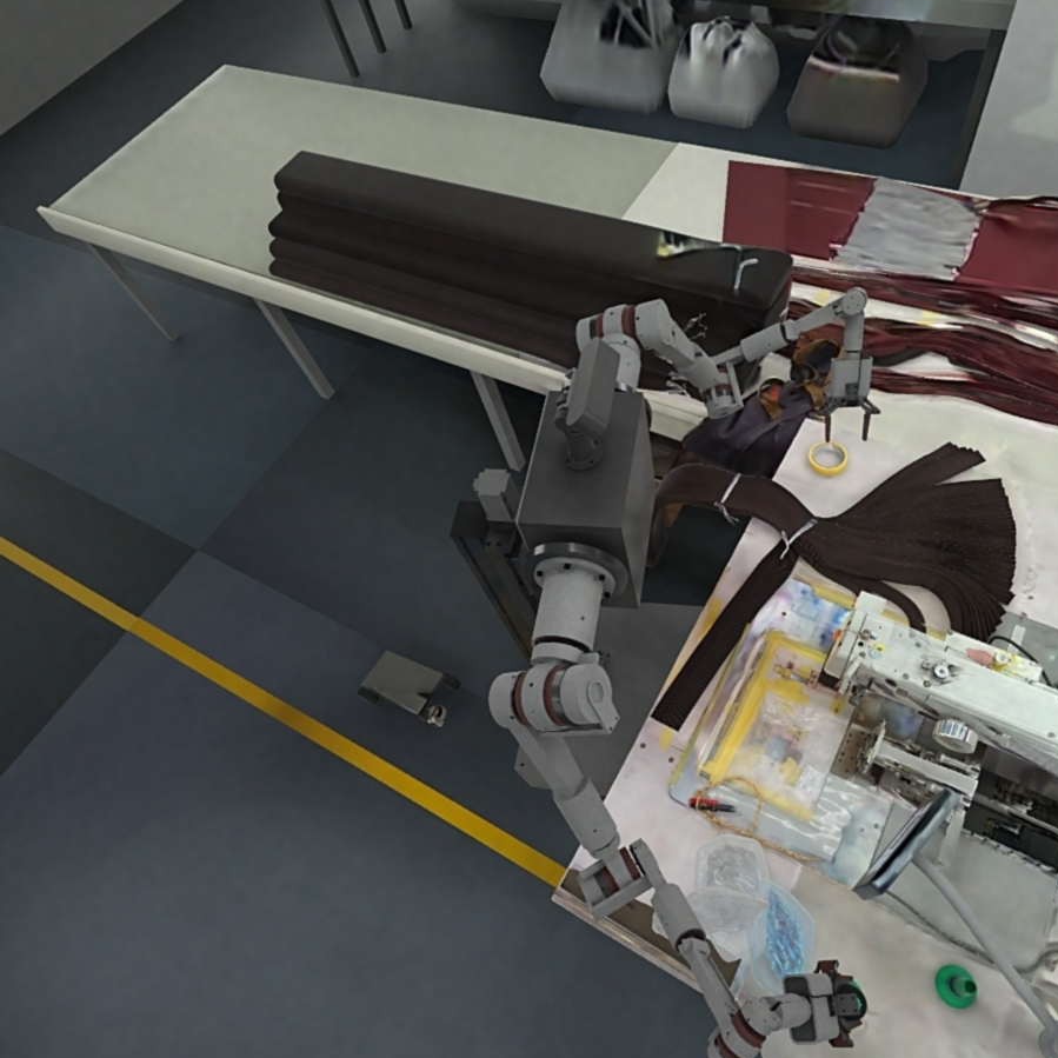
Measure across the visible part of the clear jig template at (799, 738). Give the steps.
True span ≈ 33.5 cm
Edges: (756, 824), (826, 686)
Apparent span = √((826 - 756)² + (824 - 686)²) = 155 px
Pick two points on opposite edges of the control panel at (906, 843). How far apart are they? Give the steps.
True span ≈ 23.5 cm
Edges: (861, 898), (951, 789)
Apparent span = √((951 - 861)² + (898 - 789)²) = 141 px
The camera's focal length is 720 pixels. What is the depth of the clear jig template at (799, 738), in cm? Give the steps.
Distance from the camera = focal length × true span / apparent span = 720 × 33.5 / 155 = 155.6 cm
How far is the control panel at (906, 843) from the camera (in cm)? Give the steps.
Distance from the camera = focal length × true span / apparent span = 720 × 23.5 / 141 = 120.0 cm
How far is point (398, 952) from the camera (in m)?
2.193
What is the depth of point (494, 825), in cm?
233.4
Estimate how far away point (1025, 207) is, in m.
2.290
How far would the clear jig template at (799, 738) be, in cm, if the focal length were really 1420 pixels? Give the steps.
Distance from the camera = focal length × true span / apparent span = 1420 × 33.5 / 155 = 306.9 cm
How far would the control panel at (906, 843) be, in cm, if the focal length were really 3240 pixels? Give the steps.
Distance from the camera = focal length × true span / apparent span = 3240 × 23.5 / 141 = 540.0 cm
